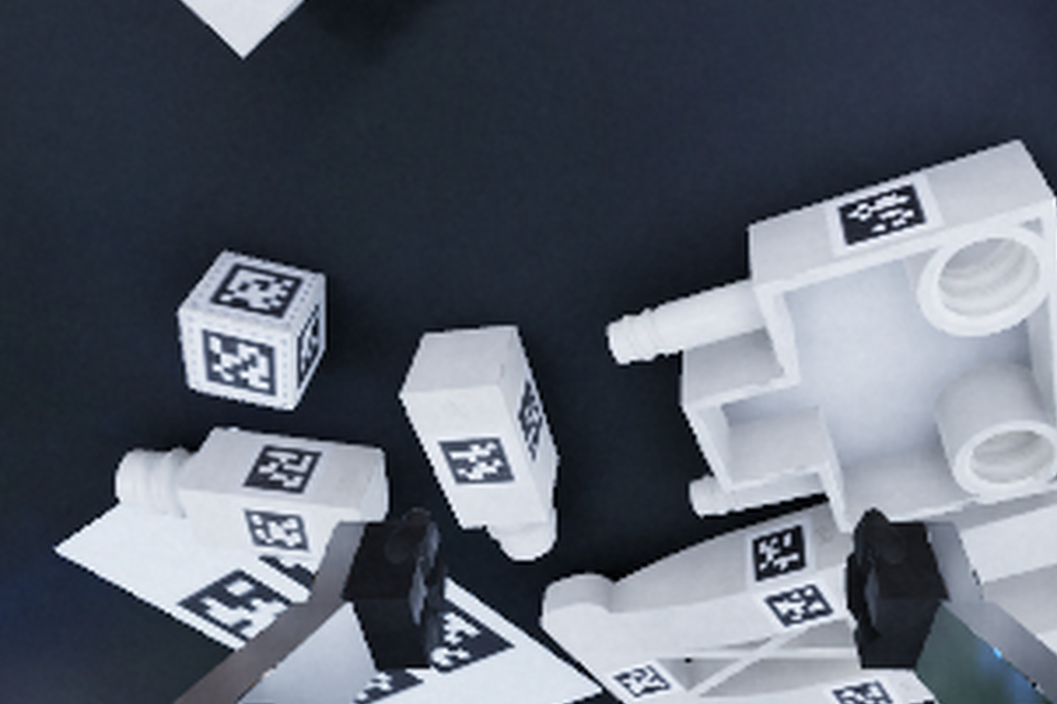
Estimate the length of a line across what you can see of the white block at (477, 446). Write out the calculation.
Real size: about 3.8 cm
Opposite edges: (430, 462), (545, 424)
Size in pixels = sqrt((545 - 430)^2 + (462 - 424)^2) = 121 px
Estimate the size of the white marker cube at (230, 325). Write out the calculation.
Real size: about 4.2 cm
Opposite edges: (179, 313), (324, 348)
Size in pixels = sqrt((324 - 179)^2 + (348 - 313)^2) = 149 px
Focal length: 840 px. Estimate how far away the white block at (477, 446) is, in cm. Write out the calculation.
Distance from the camera = focal length * real size / size in pixels = 840 * 3.8 / 121 = 26.4 cm
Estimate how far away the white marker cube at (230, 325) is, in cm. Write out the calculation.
Distance from the camera = focal length * real size / size in pixels = 840 * 4.2 / 149 = 23.7 cm
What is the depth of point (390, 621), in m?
0.122
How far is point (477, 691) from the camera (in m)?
0.418
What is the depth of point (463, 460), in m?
0.260
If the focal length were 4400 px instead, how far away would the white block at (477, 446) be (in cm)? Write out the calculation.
Distance from the camera = focal length * real size / size in pixels = 4400 * 3.8 / 121 = 138.2 cm
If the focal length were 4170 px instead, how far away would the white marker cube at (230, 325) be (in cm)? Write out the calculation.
Distance from the camera = focal length * real size / size in pixels = 4170 * 4.2 / 149 = 117.5 cm
